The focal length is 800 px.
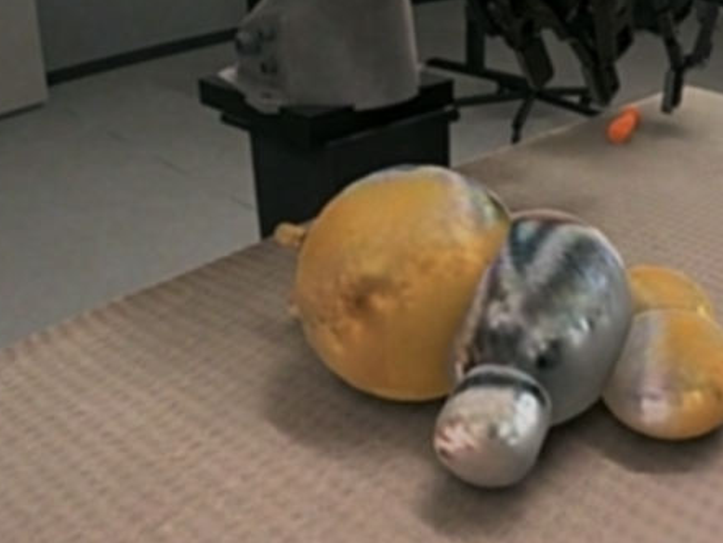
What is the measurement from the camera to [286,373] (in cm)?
38.4

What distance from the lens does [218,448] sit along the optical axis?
0.337 m

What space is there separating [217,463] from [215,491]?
1.7cm

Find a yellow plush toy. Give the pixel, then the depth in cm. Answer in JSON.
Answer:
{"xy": [466, 271], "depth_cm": 31.3}

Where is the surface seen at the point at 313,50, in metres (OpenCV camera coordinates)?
(-0.043, -0.190, 0.675)

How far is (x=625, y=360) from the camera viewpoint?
0.312 meters

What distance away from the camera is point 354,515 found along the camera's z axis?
29.7cm

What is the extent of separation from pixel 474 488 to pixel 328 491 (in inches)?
2.26

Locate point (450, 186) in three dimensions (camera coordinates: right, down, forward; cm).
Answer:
(3.7, -3.5, 33.0)

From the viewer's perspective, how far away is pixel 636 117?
2.233 ft

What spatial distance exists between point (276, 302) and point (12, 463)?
172 millimetres

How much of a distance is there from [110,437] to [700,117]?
60.9 cm

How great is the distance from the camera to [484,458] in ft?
0.916

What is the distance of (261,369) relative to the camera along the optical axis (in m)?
0.387

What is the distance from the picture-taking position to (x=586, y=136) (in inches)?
26.16
